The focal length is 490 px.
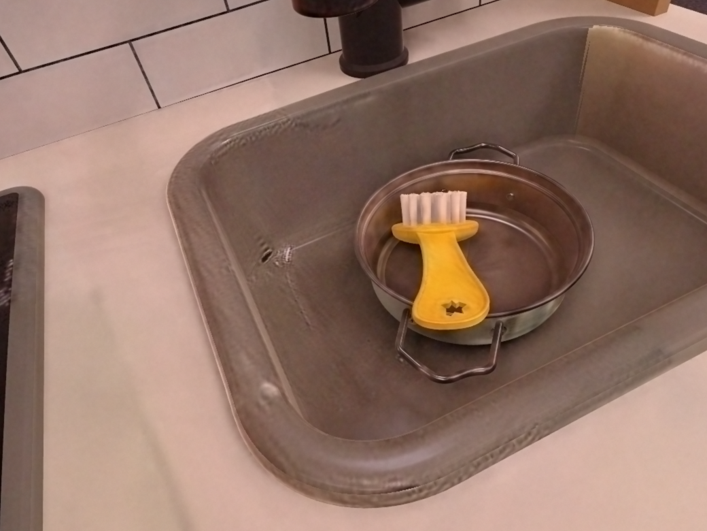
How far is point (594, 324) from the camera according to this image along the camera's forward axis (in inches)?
8.15

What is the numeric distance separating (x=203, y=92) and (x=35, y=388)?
0.583 feet

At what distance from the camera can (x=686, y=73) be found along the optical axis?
0.739 ft

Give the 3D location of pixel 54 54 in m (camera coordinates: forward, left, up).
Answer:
(0.224, 0.137, 0.096)

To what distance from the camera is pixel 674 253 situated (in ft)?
0.75

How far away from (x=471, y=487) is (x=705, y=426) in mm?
56

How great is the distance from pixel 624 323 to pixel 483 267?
0.205 feet

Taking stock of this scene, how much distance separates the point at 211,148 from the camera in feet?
0.70

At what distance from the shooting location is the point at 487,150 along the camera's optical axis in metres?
0.28

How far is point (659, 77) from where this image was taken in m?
0.24

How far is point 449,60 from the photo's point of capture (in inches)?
9.63

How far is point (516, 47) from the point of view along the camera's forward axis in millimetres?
253

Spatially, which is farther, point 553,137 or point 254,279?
point 553,137

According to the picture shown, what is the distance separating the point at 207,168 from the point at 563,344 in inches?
6.52

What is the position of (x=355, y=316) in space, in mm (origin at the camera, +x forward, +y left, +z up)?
(225, -1, -23)

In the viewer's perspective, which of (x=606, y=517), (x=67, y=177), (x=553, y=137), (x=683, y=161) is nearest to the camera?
(x=606, y=517)

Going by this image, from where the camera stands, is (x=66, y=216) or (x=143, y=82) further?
(x=143, y=82)
